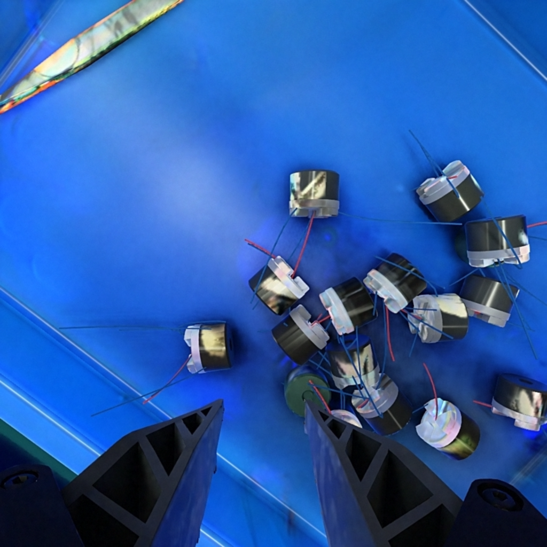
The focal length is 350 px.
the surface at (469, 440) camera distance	6 inches
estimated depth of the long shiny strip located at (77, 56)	5 inches
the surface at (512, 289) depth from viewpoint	5 inches
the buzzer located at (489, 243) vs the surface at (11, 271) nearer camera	The buzzer located at (489, 243)
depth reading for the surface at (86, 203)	6 inches
